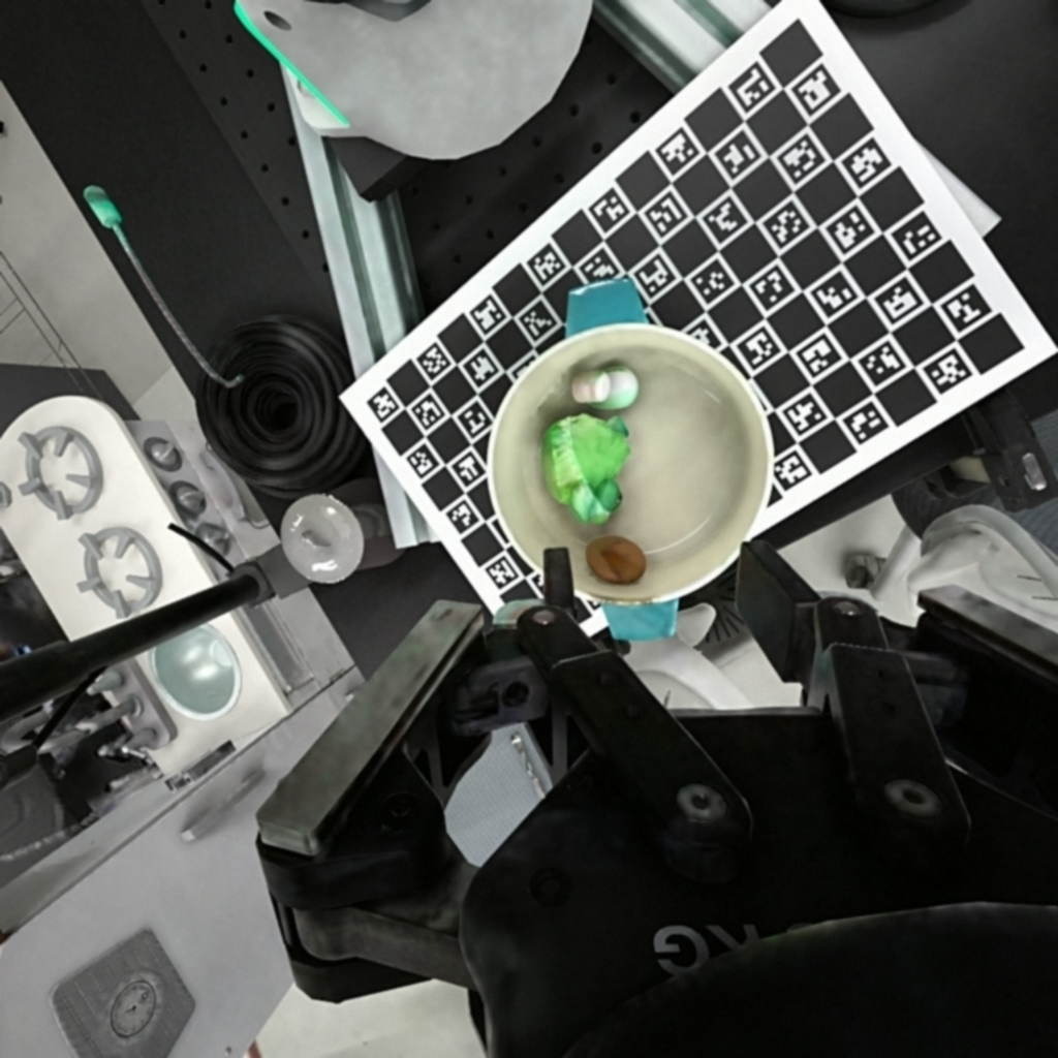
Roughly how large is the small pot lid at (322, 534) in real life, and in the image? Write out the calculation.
Physical size ≈ 5.4 cm
Edges: (322, 495), (322, 582)
Apparent size = 582 - 495 = 87 px
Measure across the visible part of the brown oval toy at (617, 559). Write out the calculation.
Physical size ≈ 3.1 cm
Edges: (586, 559), (646, 559)
Apparent size = 646 - 586 = 60 px
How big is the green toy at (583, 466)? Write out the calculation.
Physical size ≈ 5.4 cm
Edges: (580, 523), (587, 415)
Apparent size = √((587 - 580)² + (523 - 415)²) = 108 px
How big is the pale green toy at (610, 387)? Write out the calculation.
Physical size ≈ 3.4 cm
Edges: (572, 387), (638, 387)
Apparent size = 638 - 572 = 66 px
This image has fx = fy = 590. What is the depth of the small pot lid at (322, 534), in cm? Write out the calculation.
Distance from the camera = focal length · physical size / apparent size = 590 · 5.4 / 87 = 36.6 cm
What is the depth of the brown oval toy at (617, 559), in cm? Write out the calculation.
Distance from the camera = focal length · physical size / apparent size = 590 · 3.1 / 60 = 30.5 cm
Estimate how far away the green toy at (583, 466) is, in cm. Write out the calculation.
Distance from the camera = focal length · physical size / apparent size = 590 · 5.4 / 108 = 29.5 cm
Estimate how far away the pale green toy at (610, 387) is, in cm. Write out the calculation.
Distance from the camera = focal length · physical size / apparent size = 590 · 3.4 / 66 = 30.4 cm
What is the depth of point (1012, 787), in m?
0.106
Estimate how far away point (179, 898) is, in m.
0.634
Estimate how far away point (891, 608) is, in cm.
107.9
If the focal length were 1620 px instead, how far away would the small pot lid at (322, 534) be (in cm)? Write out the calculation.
Distance from the camera = focal length · physical size / apparent size = 1620 · 5.4 / 87 = 100.6 cm
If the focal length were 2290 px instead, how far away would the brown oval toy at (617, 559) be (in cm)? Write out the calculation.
Distance from the camera = focal length · physical size / apparent size = 2290 · 3.1 / 60 = 118.3 cm
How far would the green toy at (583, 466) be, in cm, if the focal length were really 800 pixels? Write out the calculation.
Distance from the camera = focal length · physical size / apparent size = 800 · 5.4 / 108 = 40.0 cm
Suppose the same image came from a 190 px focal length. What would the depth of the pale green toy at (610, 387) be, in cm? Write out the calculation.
Distance from the camera = focal length · physical size / apparent size = 190 · 3.4 / 66 = 9.8 cm
